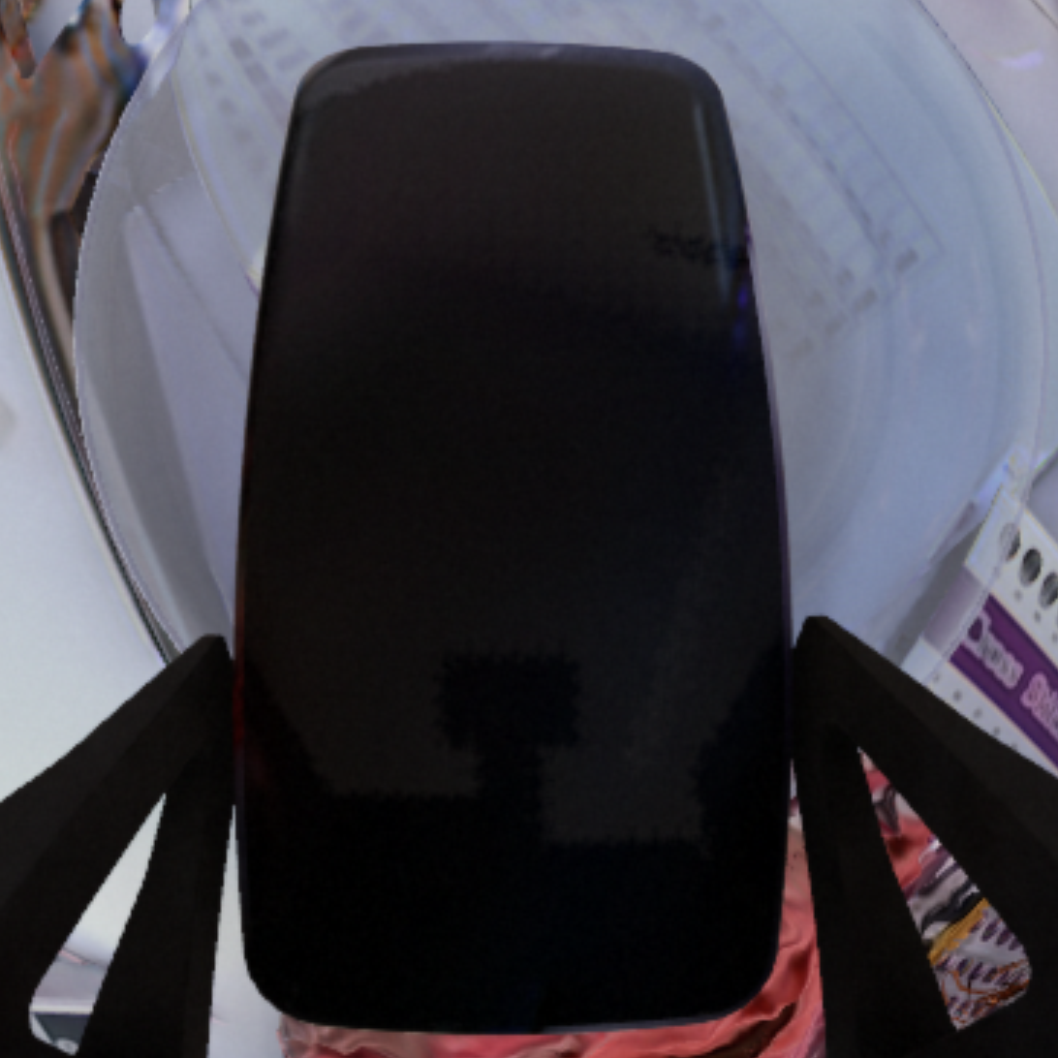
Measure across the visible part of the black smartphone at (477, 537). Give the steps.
Physical size ≈ 8.0 cm
Opposite edges: (238, 537), (786, 537)
Size in the image = 786 − 238 = 548 px
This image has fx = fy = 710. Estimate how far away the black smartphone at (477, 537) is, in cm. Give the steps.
Distance = focal length × physical size / size in the image = 710 × 8.0 / 548 = 10.4 cm
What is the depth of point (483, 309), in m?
0.102
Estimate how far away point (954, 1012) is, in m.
0.229
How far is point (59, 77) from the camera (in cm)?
11.4
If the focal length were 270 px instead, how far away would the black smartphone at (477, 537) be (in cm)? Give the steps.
Distance = focal length × physical size / size in the image = 270 × 8.0 / 548 = 3.9 cm
